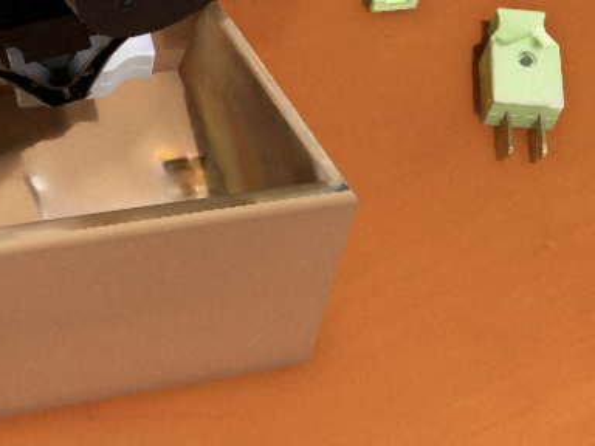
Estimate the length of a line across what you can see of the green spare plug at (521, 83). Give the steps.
Physical span ≈ 3.0 cm
Endpoints: (480, 86), (562, 81)
Span in pixels = √((562 - 480)² + (86 - 81)²) = 82 px
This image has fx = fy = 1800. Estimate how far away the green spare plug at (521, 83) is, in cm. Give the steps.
Depth = focal length · physical span / span in pixels = 1800 · 3.0 / 82 = 65.9 cm
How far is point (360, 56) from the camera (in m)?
0.684
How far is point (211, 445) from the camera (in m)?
0.599
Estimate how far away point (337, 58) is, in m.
0.683
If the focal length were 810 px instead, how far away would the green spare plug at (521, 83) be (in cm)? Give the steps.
Depth = focal length · physical span / span in pixels = 810 · 3.0 / 82 = 29.6 cm
